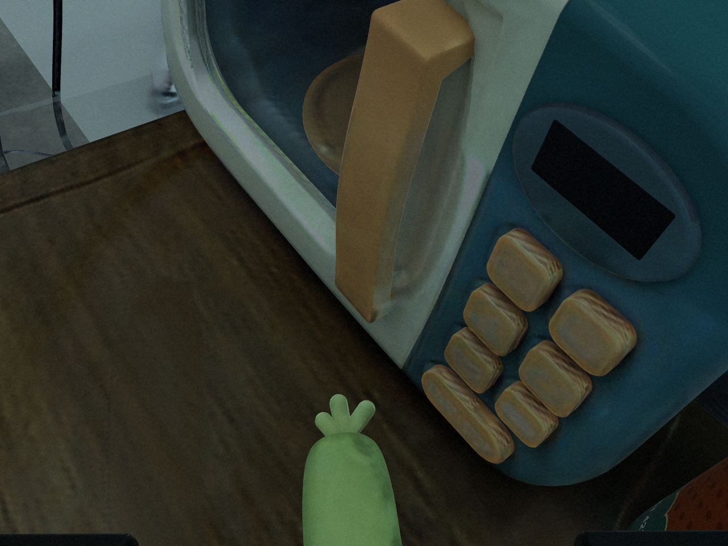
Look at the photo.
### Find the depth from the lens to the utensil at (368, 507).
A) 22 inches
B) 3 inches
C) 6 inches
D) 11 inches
C)

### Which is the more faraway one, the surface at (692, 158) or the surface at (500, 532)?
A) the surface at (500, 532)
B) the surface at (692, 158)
A)

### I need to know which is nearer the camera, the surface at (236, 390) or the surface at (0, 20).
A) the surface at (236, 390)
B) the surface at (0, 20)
A)

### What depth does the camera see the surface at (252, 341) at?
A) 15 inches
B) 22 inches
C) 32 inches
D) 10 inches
D)

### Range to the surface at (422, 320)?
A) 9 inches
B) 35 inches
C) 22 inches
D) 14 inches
A)

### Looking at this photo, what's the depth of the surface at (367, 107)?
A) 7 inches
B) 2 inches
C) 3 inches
A)

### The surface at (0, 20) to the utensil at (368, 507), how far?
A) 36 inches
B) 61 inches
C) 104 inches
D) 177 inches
B)

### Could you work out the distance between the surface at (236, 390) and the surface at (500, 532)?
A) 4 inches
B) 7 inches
A)

